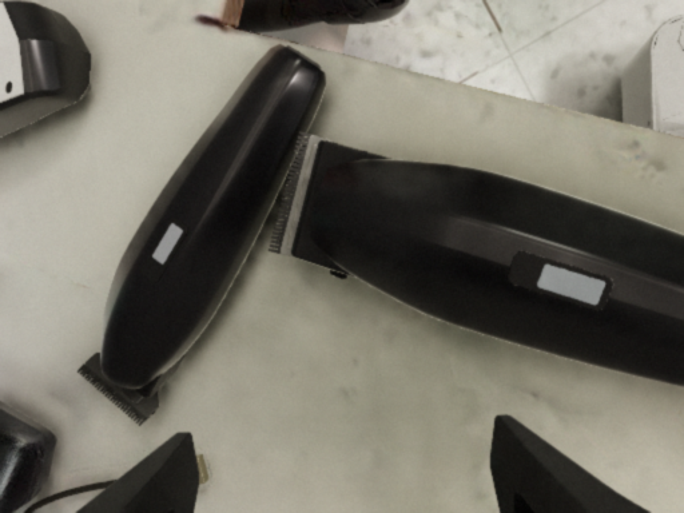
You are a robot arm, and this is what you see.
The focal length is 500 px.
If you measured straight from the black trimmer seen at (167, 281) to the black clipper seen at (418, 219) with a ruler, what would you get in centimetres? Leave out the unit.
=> 9.8
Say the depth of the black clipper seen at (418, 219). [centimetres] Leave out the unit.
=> 14.4
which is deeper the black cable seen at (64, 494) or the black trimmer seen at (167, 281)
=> black cable
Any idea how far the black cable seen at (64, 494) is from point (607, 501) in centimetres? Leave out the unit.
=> 25.4
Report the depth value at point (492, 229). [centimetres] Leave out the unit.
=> 13.8
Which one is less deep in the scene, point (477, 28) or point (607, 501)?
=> point (607, 501)
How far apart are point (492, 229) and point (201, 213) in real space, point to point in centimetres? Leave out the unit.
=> 10.2
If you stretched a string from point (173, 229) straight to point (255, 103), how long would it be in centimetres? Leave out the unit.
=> 5.4
